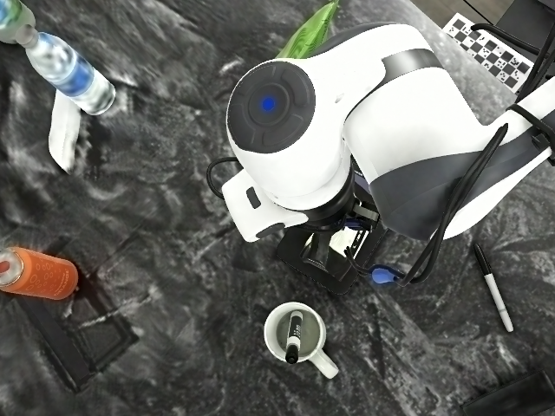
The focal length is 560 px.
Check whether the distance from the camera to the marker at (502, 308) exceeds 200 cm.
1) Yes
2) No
2
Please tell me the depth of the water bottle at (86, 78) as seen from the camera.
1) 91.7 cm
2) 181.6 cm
1
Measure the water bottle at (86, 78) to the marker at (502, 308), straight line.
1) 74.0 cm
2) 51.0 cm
1
